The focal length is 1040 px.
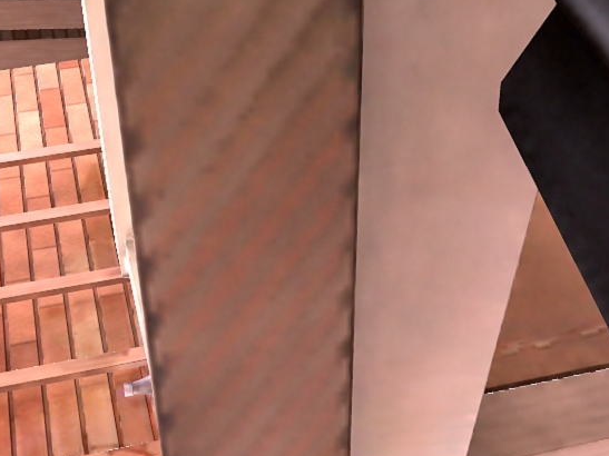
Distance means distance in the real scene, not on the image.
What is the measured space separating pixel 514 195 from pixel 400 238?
0.02m

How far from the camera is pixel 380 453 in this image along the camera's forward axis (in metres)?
0.22

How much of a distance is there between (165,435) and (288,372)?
1.3 centimetres

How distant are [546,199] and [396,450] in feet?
0.47

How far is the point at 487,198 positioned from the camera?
6.72 inches

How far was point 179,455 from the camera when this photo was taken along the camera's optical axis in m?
0.10

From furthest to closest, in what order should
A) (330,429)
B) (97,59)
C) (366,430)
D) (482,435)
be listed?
(97,59)
(482,435)
(366,430)
(330,429)

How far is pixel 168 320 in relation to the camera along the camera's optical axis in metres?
0.09

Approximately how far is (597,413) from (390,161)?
0.15 m

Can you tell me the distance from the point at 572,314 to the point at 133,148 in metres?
0.25

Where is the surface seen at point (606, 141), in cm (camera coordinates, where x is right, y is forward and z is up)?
(2.3, 7.9, 0.6)

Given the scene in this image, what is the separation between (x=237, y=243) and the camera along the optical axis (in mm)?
84

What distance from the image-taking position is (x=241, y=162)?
79mm

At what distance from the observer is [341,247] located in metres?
0.09

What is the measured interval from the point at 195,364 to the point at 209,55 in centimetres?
3.0

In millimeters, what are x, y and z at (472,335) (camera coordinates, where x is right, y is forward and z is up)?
(32, 198, -20)

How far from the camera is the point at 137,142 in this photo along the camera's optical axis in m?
0.08

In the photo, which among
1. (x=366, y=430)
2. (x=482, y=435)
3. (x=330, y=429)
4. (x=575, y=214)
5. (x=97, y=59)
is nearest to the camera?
(x=575, y=214)

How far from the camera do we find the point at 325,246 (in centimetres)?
8.6

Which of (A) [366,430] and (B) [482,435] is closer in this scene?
(A) [366,430]

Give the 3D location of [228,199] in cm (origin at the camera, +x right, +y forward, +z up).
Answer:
(-0.6, 8.1, 0.2)

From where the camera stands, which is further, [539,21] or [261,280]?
[539,21]
